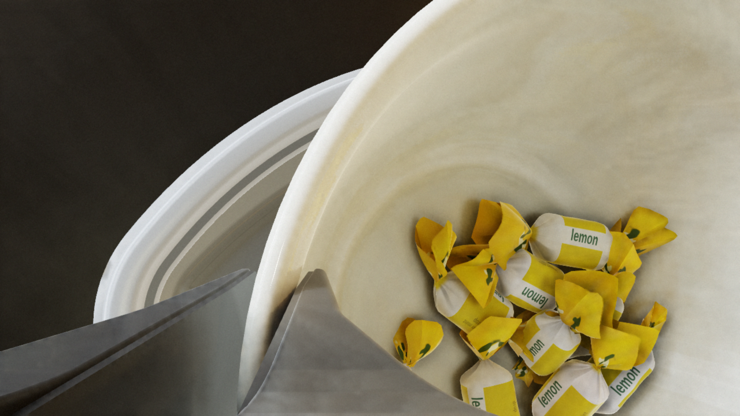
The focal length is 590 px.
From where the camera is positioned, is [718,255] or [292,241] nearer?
[292,241]

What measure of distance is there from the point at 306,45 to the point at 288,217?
18.9 cm

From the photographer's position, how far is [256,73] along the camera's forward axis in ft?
0.81

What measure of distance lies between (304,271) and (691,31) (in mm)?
103

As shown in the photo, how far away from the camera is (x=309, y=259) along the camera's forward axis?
144mm

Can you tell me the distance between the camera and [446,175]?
172mm

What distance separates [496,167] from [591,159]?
0.03 meters

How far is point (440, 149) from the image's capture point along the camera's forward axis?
0.17m

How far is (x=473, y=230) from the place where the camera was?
171 millimetres

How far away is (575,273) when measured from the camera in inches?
6.56

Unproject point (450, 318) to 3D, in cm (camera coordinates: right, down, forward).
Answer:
(2.2, 3.1, 16.4)

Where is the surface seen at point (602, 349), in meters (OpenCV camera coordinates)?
(0.064, 0.039, 0.162)

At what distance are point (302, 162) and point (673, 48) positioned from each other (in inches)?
3.94

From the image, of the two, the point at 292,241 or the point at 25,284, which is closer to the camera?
the point at 292,241

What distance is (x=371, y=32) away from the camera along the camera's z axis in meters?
0.27

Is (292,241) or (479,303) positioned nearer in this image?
(292,241)

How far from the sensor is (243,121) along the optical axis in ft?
0.80
